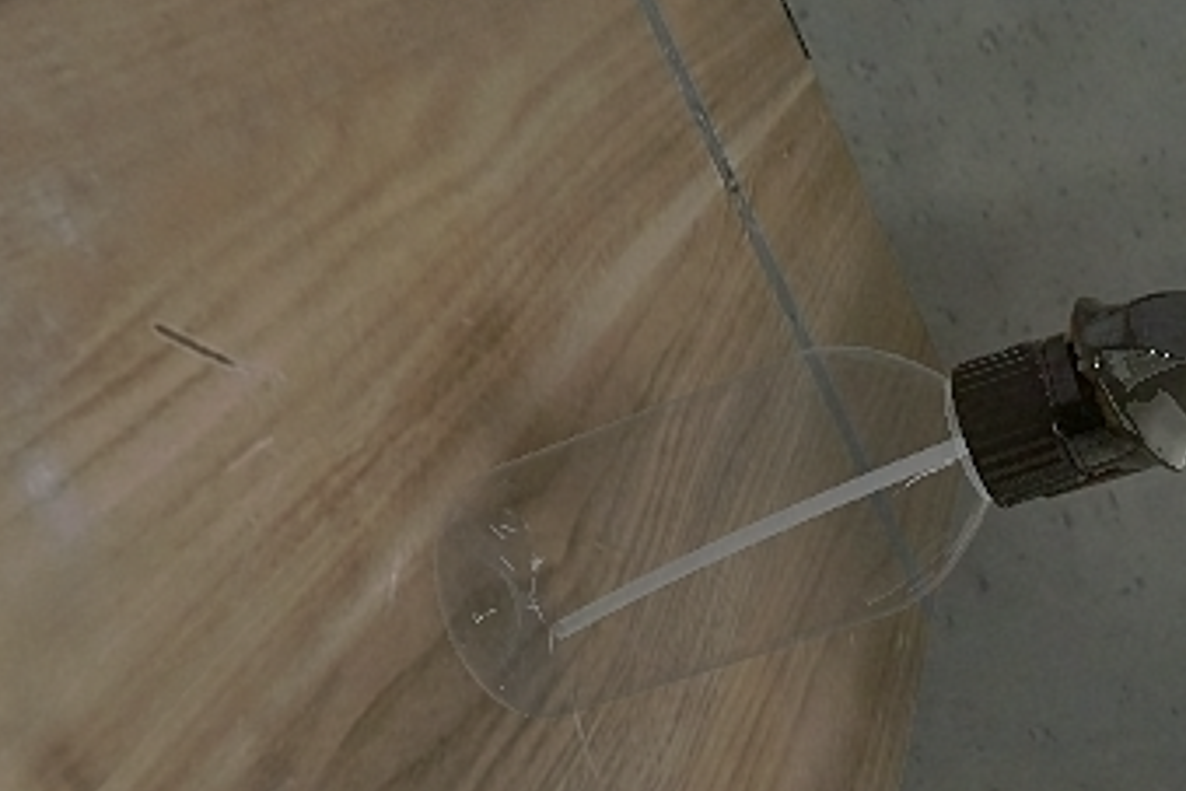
1. Distance, the black spray cap at pixel [1163, 362] to the clear spray bottle at pixel [582, 603]? Tell me briefly.
Roughly 12.9 cm in a straight line.
2. Does the clear spray bottle at pixel [582, 603] measure less than 3 cm from side to side? True or false?
false
3. What is the true length of the clear spray bottle at pixel [582, 603], not its size in pixels? Tell me briefly.
I make the clear spray bottle at pixel [582, 603] about 11.9 cm.
